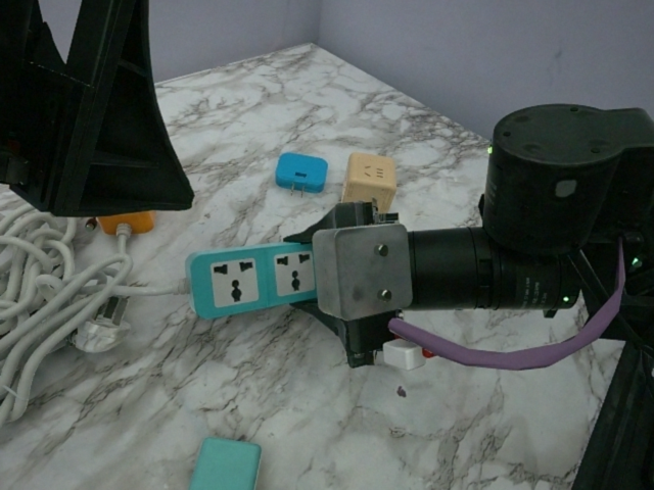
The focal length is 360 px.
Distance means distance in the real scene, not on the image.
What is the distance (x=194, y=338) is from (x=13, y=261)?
0.540 feet

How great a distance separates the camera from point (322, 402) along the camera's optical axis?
29.6cm

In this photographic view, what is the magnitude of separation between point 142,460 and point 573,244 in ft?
1.01

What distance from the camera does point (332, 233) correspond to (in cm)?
15.7

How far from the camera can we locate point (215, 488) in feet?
0.75

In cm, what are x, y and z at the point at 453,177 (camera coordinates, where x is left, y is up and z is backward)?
(-18.5, 10.0, -52.4)

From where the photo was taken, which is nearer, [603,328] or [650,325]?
[603,328]

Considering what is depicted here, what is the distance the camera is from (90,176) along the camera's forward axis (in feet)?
0.52

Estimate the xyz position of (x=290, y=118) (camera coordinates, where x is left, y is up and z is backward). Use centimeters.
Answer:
(5.7, 19.8, -56.2)

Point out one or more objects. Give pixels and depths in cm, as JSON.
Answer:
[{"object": "blue plug adapter", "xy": [307, 173], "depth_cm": 45.7}, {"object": "teal power strip", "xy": [291, 271], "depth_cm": 29.5}, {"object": "tangled white cable", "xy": [51, 324], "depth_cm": 25.0}]

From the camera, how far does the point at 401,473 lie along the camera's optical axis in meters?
0.27

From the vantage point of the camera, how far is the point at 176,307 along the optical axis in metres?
0.33

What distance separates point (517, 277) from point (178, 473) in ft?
0.87

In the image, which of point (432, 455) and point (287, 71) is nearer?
point (432, 455)

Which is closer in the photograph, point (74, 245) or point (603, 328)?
point (603, 328)

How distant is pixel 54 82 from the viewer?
0.13 metres

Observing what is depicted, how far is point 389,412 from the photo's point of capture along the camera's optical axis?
29.9 cm

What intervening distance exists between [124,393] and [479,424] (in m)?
0.29
